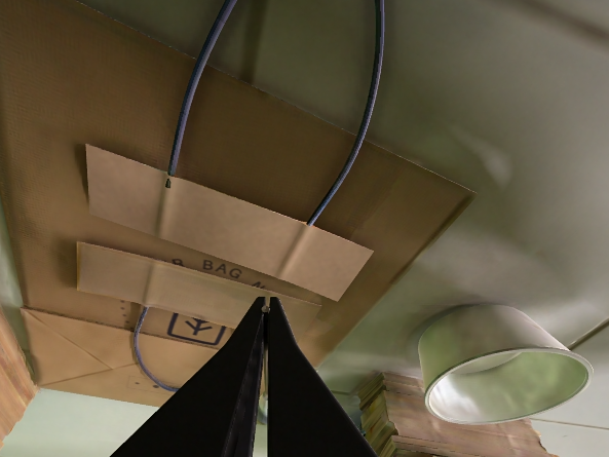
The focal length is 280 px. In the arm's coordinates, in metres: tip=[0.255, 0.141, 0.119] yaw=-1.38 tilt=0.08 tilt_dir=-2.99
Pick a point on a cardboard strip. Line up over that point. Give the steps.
Cardboard strip: pixel (315, 260)
Where the gripper would land: (274, 225)
Offset right in the picture ≈ 0.026 m
Offset up in the picture ≈ -0.024 m
Picture right, in the arm's axes = (cos(yaw), sin(yaw)) = (cos(-1.38), sin(-1.38)) = (0.190, -0.982)
Picture up, in the arm's axes = (-sin(yaw), cos(yaw)) = (0.982, 0.190)
Move = offset right × picture right + offset up × picture up = 0.026 × (0.190, -0.982) + (-0.024) × (0.982, 0.190) = (-0.019, -0.030) m
Target = tip + move = (0.255, 0.141) + (-0.019, -0.030) = (0.236, 0.111) m
Distance to move = √((-0.019)² + (-0.030)²) = 0.036 m
Already lined up (within 0.02 m)? 0.036 ≥ 0.02, so no
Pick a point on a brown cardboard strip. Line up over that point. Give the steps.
Brown cardboard strip: pixel (107, 266)
Where the gripper would land: (274, 225)
Offset right in the picture ≈ -0.102 m
Offset up in the picture ≈ -0.033 m
Picture right, in the arm's axes = (cos(yaw), sin(yaw)) = (cos(-1.38), sin(-1.38)) = (0.190, -0.982)
Picture up, in the arm's axes = (-sin(yaw), cos(yaw)) = (0.982, 0.190)
Move = offset right × picture right + offset up × picture up = -0.102 × (0.190, -0.982) + (-0.033) × (0.982, 0.190) = (-0.052, 0.094) m
Target = tip + move = (0.255, 0.141) + (-0.052, 0.094) = (0.203, 0.235) m
Distance to move = √((-0.052)² + 0.094²) = 0.107 m
Already lined up (within 0.02 m)? 0.107 ≥ 0.02, so no
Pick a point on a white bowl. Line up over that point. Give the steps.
White bowl: pixel (491, 366)
Where the gripper would land: (274, 225)
Offset right in the picture ≈ 0.192 m
Offset up in the picture ≈ -0.140 m
Picture right, in the arm's axes = (cos(yaw), sin(yaw)) = (cos(-1.38), sin(-1.38)) = (0.190, -0.982)
Picture up, in the arm's axes = (-sin(yaw), cos(yaw)) = (0.982, 0.190)
Move = offset right × picture right + offset up × picture up = 0.192 × (0.190, -0.982) + (-0.140) × (0.982, 0.190) = (-0.101, -0.215) m
Target = tip + move = (0.255, 0.141) + (-0.101, -0.215) = (0.154, -0.074) m
Distance to move = √((-0.101)² + (-0.215)²) = 0.238 m
Already lined up (within 0.02 m)? 0.238 ≥ 0.02, so no
